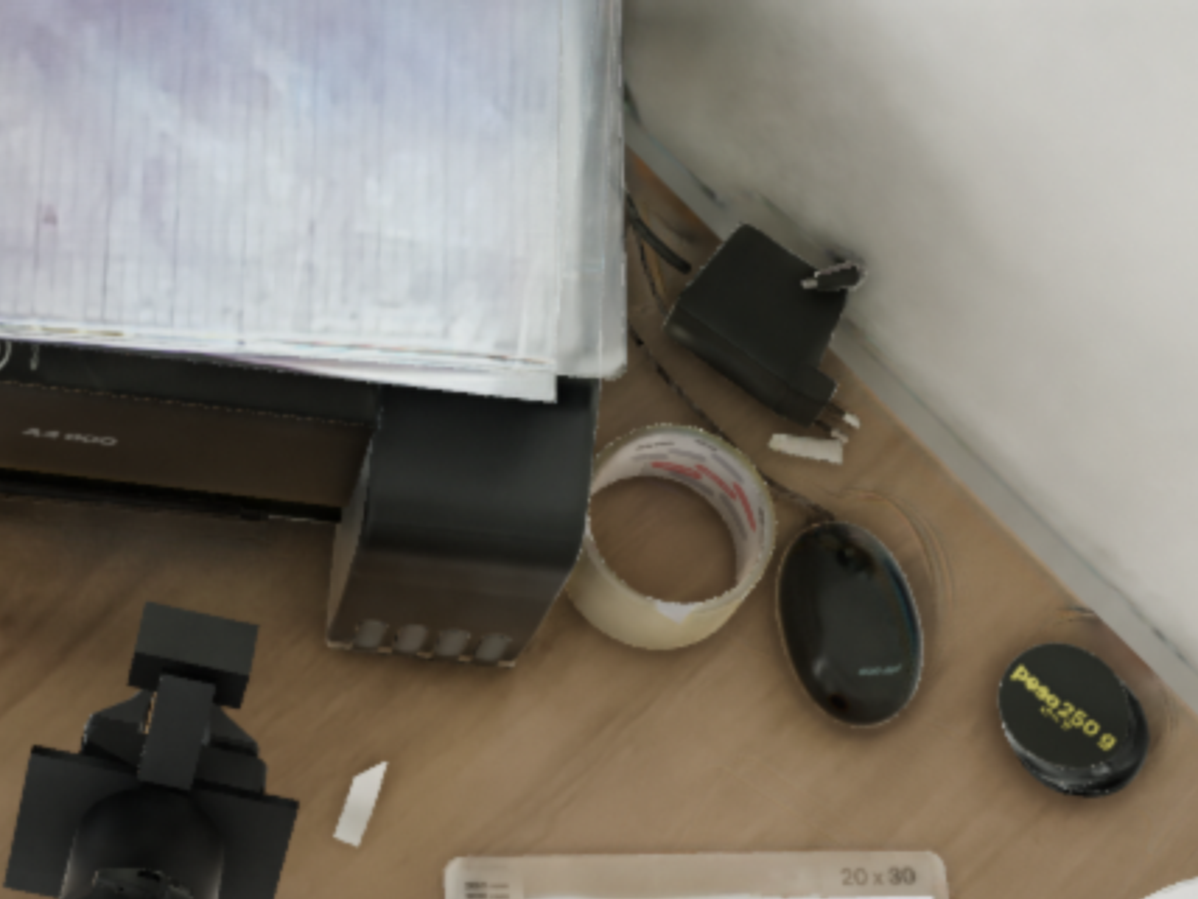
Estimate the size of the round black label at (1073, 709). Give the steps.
True span ~ 6.0 cm
Opposite edges: (1004, 675), (1126, 736)
Span in pixels = sqrt((1126 - 1004)**2 + (736 - 675)**2) = 136 px
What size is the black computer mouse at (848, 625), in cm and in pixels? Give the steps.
True span ~ 9.5 cm
Opposite edges: (815, 524), (881, 722)
Span in pixels = sqrt((881 - 815)**2 + (722 - 524)**2) = 209 px
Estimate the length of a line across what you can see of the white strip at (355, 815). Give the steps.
True span ~ 3.4 cm
Opposite edges: (346, 842), (372, 767)
Span in pixels = sqrt((372 - 346)**2 + (842 - 767)**2) = 79 px
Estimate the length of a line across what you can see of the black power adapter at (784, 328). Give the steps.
True span ~ 6.9 cm
Opposite edges: (750, 397), (816, 266)
Span in pixels = sqrt((816 - 750)**2 + (397 - 266)**2) = 147 px
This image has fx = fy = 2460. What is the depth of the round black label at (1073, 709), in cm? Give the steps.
Depth = focal length * true span / span in pixels = 2460 * 6.0 / 136 = 108.5 cm
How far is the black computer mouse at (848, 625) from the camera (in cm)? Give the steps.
Depth = focal length * true span / span in pixels = 2460 * 9.5 / 209 = 111.8 cm
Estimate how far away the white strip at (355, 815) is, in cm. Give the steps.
Depth = focal length * true span / span in pixels = 2460 * 3.4 / 79 = 105.9 cm
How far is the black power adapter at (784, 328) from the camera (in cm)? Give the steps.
Depth = focal length * true span / span in pixels = 2460 * 6.9 / 147 = 115.5 cm
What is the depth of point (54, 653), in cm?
106.8
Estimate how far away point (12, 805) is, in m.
1.043
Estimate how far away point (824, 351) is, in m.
1.139
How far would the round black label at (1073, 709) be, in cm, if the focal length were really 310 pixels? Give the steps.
Depth = focal length * true span / span in pixels = 310 * 6.0 / 136 = 13.7 cm
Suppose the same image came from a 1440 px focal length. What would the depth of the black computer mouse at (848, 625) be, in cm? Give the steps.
Depth = focal length * true span / span in pixels = 1440 * 9.5 / 209 = 65.5 cm
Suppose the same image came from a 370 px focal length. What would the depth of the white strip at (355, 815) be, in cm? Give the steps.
Depth = focal length * true span / span in pixels = 370 * 3.4 / 79 = 15.9 cm
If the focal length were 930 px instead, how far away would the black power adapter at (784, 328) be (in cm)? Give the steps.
Depth = focal length * true span / span in pixels = 930 * 6.9 / 147 = 43.7 cm
